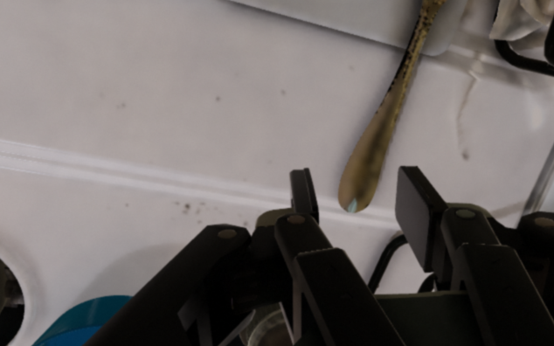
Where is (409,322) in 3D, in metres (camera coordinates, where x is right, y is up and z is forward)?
(0.027, -0.030, 0.092)

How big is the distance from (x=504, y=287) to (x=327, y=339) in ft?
0.121

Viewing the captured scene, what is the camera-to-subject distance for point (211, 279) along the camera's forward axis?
107 millimetres

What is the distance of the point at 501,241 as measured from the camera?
124 mm

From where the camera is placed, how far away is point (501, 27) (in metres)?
0.267

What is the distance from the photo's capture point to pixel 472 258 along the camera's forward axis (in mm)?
100

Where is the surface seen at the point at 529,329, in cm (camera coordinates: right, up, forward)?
(4.4, -2.7, 8.0)

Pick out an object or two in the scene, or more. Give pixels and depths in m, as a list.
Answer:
- metal spoon (365,166): 0.268 m
- black metal rack (402,240): 0.313 m

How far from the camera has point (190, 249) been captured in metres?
0.114

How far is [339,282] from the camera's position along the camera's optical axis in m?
0.093

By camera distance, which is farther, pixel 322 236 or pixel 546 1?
pixel 546 1

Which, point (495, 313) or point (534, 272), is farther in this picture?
point (534, 272)

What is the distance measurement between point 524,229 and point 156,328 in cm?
9.5

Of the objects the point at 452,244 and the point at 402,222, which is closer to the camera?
the point at 452,244

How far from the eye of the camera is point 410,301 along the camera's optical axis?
0.324ft

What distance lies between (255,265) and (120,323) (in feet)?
0.130

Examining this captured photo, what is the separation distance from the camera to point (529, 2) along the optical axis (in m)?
0.255

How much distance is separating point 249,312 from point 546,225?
8.1 cm
